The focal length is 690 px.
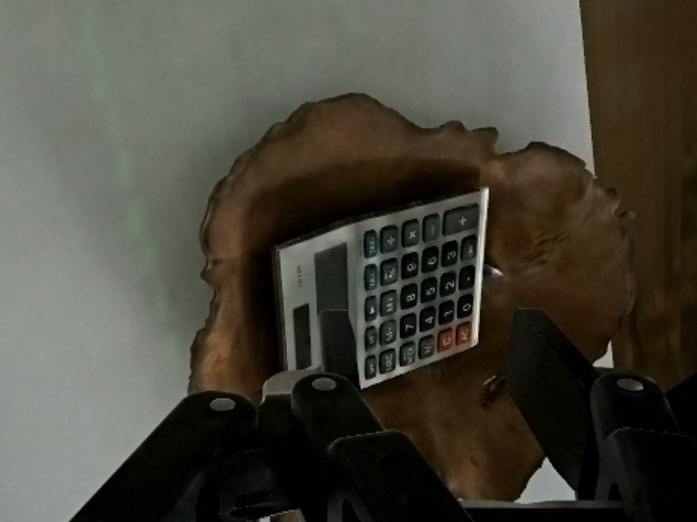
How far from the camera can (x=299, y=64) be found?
35.8 cm

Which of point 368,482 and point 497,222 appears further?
point 497,222

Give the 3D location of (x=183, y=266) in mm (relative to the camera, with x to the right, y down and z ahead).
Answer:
(-83, 3, 342)

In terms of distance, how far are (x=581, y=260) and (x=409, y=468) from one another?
15.12 inches

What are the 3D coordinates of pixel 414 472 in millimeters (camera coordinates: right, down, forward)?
(9, 28, 92)

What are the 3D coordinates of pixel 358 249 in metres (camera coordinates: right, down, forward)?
(0.004, -0.005, 0.350)

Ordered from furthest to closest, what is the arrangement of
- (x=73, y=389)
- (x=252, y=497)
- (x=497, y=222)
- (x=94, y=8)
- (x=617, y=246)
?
1. (x=617, y=246)
2. (x=497, y=222)
3. (x=73, y=389)
4. (x=94, y=8)
5. (x=252, y=497)

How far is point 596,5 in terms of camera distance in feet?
5.136

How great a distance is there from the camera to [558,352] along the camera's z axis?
14.4 cm

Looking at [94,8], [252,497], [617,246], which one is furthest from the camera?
[617,246]

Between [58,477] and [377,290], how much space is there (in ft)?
0.618

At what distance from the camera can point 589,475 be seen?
5.11 inches

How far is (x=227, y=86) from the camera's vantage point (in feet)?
1.109

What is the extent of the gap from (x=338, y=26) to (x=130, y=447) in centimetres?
24.3

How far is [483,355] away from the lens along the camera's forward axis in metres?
0.459

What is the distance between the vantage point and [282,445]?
0.379 ft

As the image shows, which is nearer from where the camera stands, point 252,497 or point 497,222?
point 252,497

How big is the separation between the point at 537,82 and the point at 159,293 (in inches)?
10.86

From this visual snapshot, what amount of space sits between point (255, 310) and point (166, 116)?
100 mm

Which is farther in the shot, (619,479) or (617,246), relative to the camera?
(617,246)

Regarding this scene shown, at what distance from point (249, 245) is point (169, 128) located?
0.219ft

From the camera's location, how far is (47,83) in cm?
29.1

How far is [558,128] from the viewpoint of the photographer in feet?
1.572
